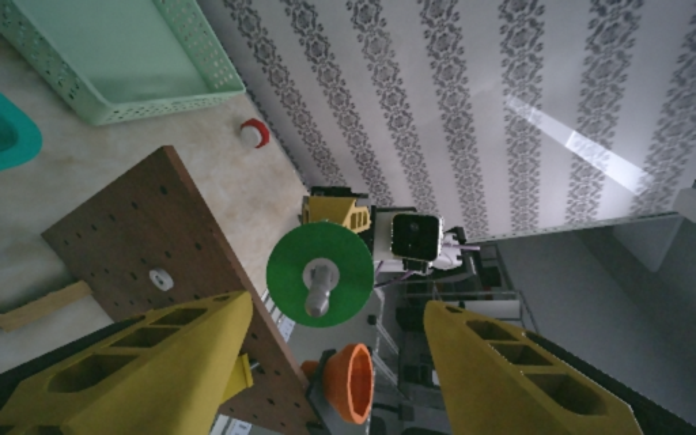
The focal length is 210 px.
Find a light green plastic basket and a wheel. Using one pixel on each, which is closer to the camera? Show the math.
Light green plastic basket: pixel (67, 49), depth ≈ 27.9 cm
Wheel: pixel (283, 282), depth ≈ 9.8 cm
Compare the depths: 9.8 < 27.9
Closer to the camera: wheel
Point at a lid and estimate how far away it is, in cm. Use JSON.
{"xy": [250, 132], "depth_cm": 48.0}
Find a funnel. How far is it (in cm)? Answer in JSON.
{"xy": [348, 400], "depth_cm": 15.4}
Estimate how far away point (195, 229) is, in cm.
13.1
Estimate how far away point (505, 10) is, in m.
0.400
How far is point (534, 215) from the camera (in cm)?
64.6
